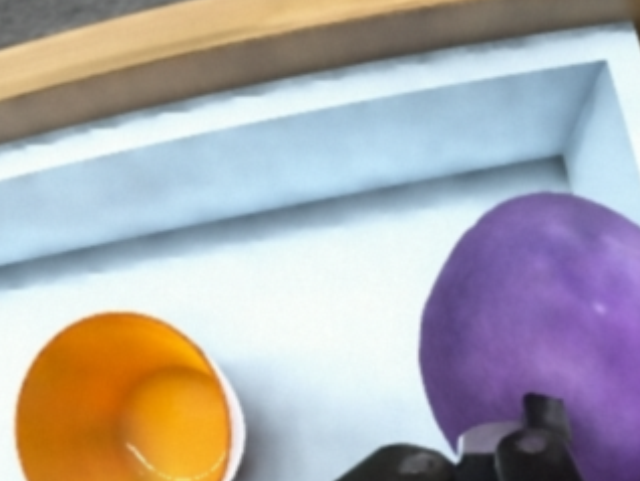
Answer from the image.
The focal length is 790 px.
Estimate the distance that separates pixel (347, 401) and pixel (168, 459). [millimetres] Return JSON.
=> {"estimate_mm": 78}
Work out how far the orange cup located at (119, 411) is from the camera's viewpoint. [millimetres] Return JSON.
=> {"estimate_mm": 316}
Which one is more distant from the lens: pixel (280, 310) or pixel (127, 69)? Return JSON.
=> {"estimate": "pixel (280, 310)"}
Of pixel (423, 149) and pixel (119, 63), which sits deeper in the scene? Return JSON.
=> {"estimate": "pixel (423, 149)"}
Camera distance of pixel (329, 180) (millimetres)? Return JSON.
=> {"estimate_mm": 319}
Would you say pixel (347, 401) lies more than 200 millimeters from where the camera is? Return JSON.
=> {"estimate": true}
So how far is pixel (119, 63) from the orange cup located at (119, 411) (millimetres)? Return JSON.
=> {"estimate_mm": 151}
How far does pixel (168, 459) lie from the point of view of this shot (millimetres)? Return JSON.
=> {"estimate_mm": 314}
